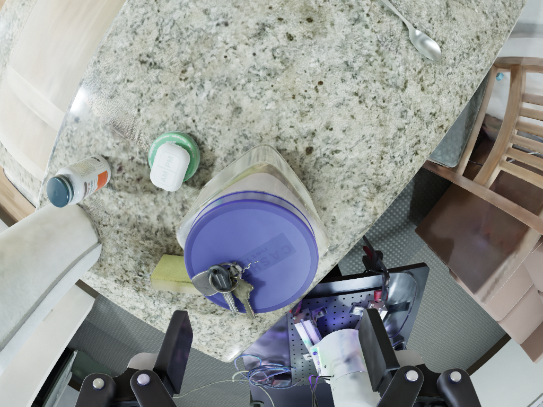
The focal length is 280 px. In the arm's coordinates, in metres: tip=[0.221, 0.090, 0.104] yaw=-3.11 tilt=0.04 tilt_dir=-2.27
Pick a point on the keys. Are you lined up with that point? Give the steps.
Keys: at (208, 282)
Where the gripper would land: (272, 237)
Offset right in the picture ≈ -0.055 m
Offset up in the picture ≈ -0.042 m
Picture right, in the arm's axes = (cos(yaw), sin(yaw)) = (cos(-3.11), sin(-3.11)) = (-1.000, -0.032)
Picture up, in the arm's axes = (-sin(yaw), cos(yaw)) = (0.032, -1.000)
Move = offset right × picture right + offset up × picture up = -0.055 × (-1.000, -0.032) + (-0.042) × (0.032, -1.000) = (0.054, 0.044) m
Target = tip + move = (0.221, 0.090) + (0.054, 0.044) = (0.275, 0.134) m
Distance to move = √(0.054² + 0.044²) = 0.070 m
Lined up (within 0.02 m)? 0.070 ≥ 0.02, so no
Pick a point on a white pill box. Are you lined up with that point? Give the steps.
White pill box: at (170, 171)
Where the gripper would land: (272, 237)
Offset right in the picture ≈ -0.124 m
Offset up in the picture ≈ 0.022 m
Picture right, in the arm's axes = (cos(yaw), sin(yaw)) = (cos(-3.11), sin(-3.11)) = (-1.000, -0.032)
Picture up, in the arm's axes = (-sin(yaw), cos(yaw)) = (0.032, -1.000)
Move = offset right × picture right + offset up × picture up = -0.124 × (-1.000, -0.032) + 0.022 × (0.032, -1.000) = (0.125, -0.018) m
Target = tip + move = (0.221, 0.090) + (0.125, -0.018) = (0.346, 0.072) m
Distance to move = √(0.125² + (-0.018)²) = 0.126 m
Lined up (within 0.02 m)? 0.126 ≥ 0.02, so no
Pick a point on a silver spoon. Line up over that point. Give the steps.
Silver spoon: at (419, 41)
Where the gripper would land: (272, 237)
Offset right in the picture ≈ 0.214 m
Offset up in the picture ≈ 0.207 m
Picture right, in the arm's axes = (cos(yaw), sin(yaw)) = (cos(-3.11), sin(-3.11)) = (-1.000, -0.032)
Picture up, in the arm's axes = (-sin(yaw), cos(yaw)) = (0.032, -1.000)
Move = offset right × picture right + offset up × picture up = 0.214 × (-1.000, -0.032) + 0.207 × (0.032, -1.000) = (-0.207, -0.214) m
Target = tip + move = (0.221, 0.090) + (-0.207, -0.214) = (0.014, -0.124) m
Distance to move = √((-0.207)² + (-0.214)²) = 0.298 m
Lined up before the move (within 0.02 m)? 0.298 ≥ 0.02, so no
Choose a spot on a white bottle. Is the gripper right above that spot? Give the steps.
White bottle: at (87, 170)
Where the gripper would land: (272, 237)
Offset right in the picture ≈ -0.241 m
Offset up in the picture ≈ 0.034 m
Picture right, in the arm's axes = (cos(yaw), sin(yaw)) = (cos(-3.11), sin(-3.11)) = (-1.000, -0.032)
Picture up, in the arm's axes = (-sin(yaw), cos(yaw)) = (0.032, -1.000)
Move = offset right × picture right + offset up × picture up = -0.241 × (-1.000, -0.032) + 0.034 × (0.032, -1.000) = (0.242, -0.026) m
Target = tip + move = (0.221, 0.090) + (0.242, -0.026) = (0.463, 0.064) m
Distance to move = √(0.242² + (-0.026)²) = 0.243 m
Lined up (within 0.02 m)? 0.243 ≥ 0.02, so no
